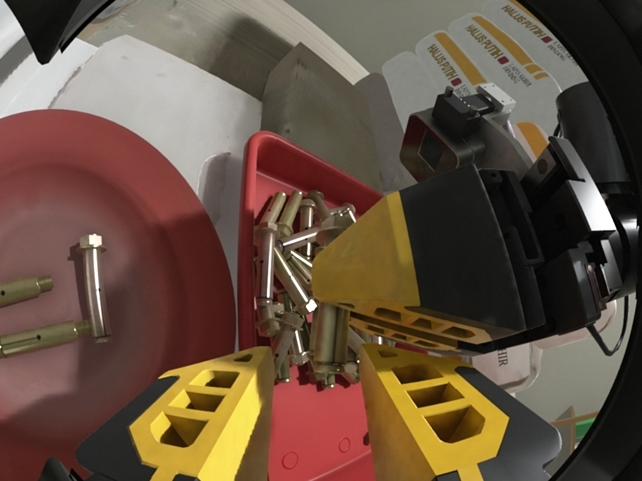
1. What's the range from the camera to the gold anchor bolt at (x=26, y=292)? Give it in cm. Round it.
8 cm
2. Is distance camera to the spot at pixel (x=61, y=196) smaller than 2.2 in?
Nope
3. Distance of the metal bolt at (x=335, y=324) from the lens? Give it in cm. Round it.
9 cm
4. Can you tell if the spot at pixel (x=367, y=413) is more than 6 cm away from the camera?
Yep
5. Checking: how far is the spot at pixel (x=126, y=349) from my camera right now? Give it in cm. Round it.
12 cm
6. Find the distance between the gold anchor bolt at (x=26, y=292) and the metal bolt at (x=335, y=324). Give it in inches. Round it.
6 in
